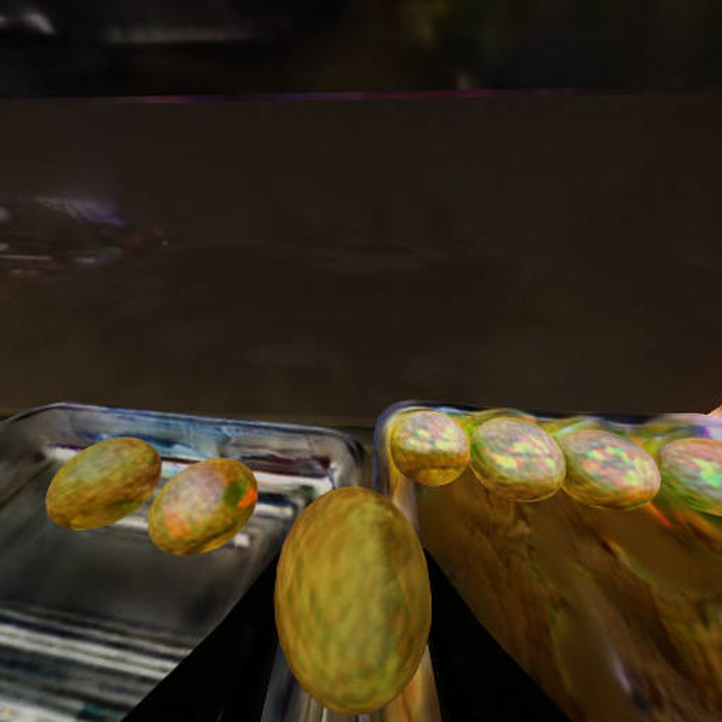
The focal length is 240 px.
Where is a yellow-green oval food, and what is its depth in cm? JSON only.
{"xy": [363, 621], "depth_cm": 6.2}
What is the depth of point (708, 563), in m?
0.15
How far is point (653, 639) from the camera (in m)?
0.12
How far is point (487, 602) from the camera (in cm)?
13.5
